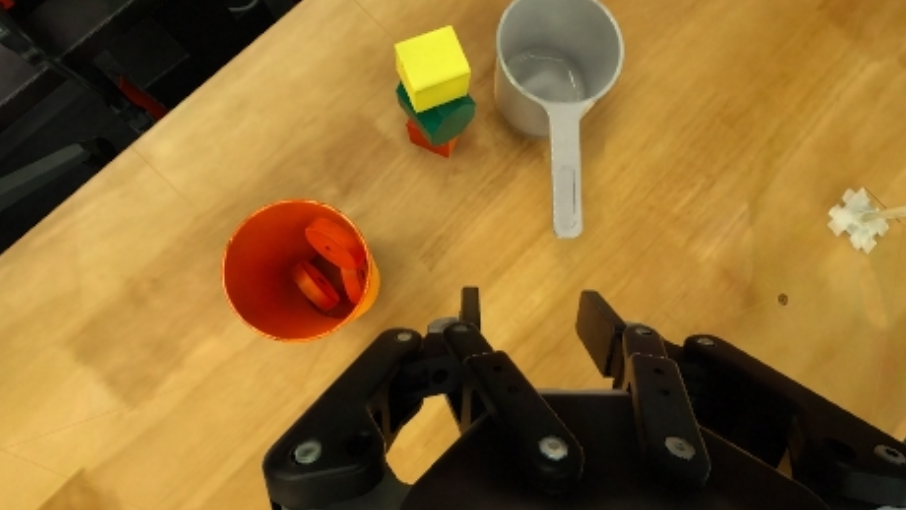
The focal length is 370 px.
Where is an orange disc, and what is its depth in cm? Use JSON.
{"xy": [306, 272], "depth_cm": 24.1}
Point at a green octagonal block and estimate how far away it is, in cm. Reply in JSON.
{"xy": [455, 121], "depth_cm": 24.5}
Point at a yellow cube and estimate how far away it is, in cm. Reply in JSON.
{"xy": [422, 69], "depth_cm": 20.3}
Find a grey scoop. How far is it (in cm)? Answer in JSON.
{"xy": [540, 101], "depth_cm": 24.3}
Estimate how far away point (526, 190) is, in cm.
29.9
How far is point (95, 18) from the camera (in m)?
0.305
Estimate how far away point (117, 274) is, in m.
0.269
